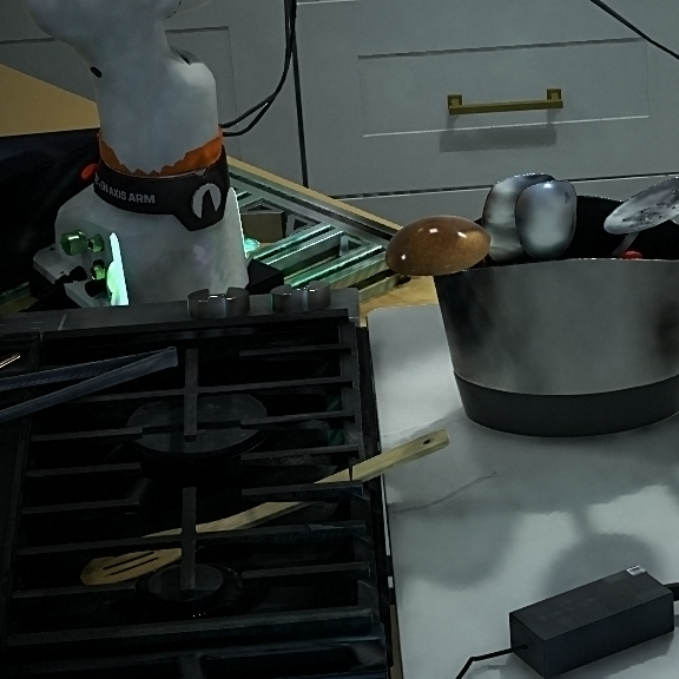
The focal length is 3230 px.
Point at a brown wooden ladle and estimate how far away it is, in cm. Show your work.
Location: (466, 249)
Endpoints: (386, 246), (489, 246)
Apparent size = 489 - 386 = 103 px
Actual size ~ 7.7 cm
Distance = focal length * actual size / apparent size = 3230 * 7.7 / 103 = 241.5 cm
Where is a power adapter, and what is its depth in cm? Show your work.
Location: (600, 611)
Endpoints: (527, 646), (672, 592)
Apparent size = sqrt((672 - 527)**2 + (646 - 592)**2) = 155 px
Actual size ~ 11.1 cm
Distance = focal length * actual size / apparent size = 3230 * 11.1 / 155 = 231.3 cm
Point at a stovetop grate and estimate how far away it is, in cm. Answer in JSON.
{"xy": [271, 624], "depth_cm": 224.2}
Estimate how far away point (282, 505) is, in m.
2.439
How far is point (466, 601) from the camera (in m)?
2.322
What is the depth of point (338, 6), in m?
4.068
